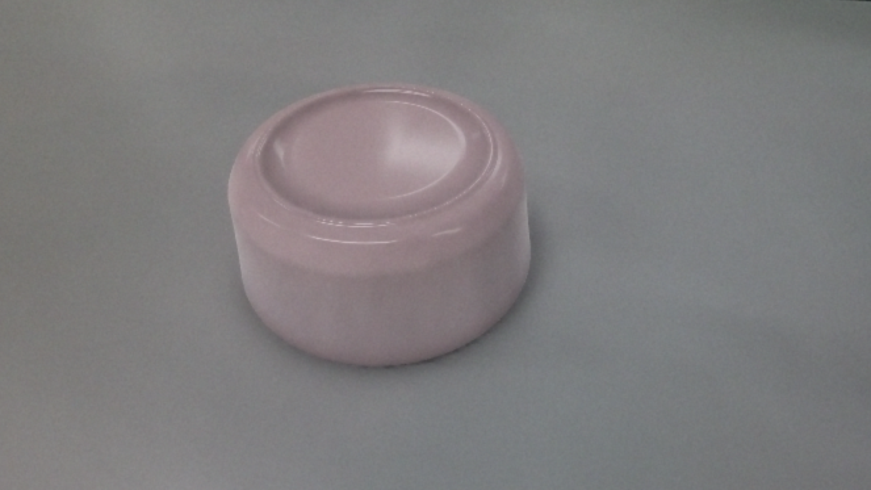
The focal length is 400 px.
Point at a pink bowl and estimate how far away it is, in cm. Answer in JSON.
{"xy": [403, 247], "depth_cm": 10.9}
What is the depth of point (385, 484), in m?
0.11
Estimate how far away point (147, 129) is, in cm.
22.9
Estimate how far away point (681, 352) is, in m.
0.14
